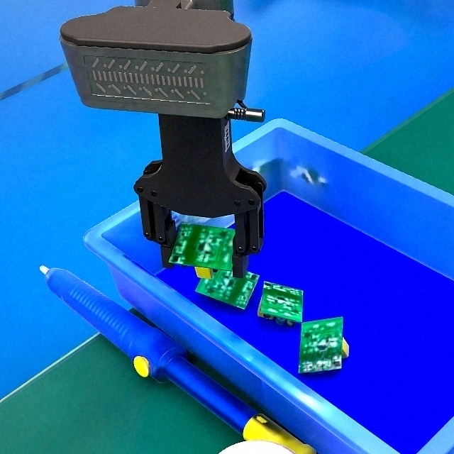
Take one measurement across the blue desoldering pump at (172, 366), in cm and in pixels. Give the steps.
Real span: about 3.2 cm
Endpoints: (161, 383), (185, 350)
Span in pixels = sqrt((185 - 161)^2 + (383 - 350)^2) = 41 px
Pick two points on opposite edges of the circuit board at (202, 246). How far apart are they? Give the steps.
Real span: about 3.9 cm
Endpoints: (199, 277), (205, 225)
Span in pixels = sqrt((205 - 199)^2 + (277 - 225)^2) = 52 px
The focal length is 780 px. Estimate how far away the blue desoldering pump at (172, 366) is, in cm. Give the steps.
Distance from the camera = focal length * real span / span in pixels = 780 * 3.2 / 41 = 60.9 cm
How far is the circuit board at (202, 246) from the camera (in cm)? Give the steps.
Distance from the camera = focal length * real span / span in pixels = 780 * 3.9 / 52 = 58.5 cm
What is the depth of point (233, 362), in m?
0.60
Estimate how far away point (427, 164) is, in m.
0.84
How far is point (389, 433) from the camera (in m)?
0.58
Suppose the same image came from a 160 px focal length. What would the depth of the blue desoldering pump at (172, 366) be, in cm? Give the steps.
Distance from the camera = focal length * real span / span in pixels = 160 * 3.2 / 41 = 12.5 cm
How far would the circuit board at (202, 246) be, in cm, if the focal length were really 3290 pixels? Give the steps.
Distance from the camera = focal length * real span / span in pixels = 3290 * 3.9 / 52 = 246.8 cm
